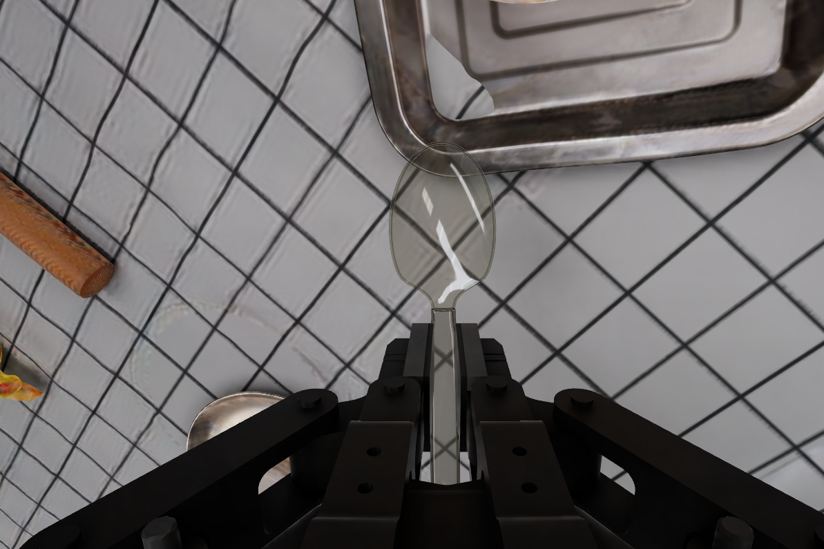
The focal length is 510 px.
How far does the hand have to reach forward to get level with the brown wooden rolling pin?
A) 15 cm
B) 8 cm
A)

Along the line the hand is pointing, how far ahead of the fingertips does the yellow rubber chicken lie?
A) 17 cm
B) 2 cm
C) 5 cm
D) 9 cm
A)

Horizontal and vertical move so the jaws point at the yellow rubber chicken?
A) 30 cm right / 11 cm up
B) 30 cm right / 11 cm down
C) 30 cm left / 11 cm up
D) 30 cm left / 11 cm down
D)

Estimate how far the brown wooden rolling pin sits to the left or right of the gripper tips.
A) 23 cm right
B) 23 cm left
B)

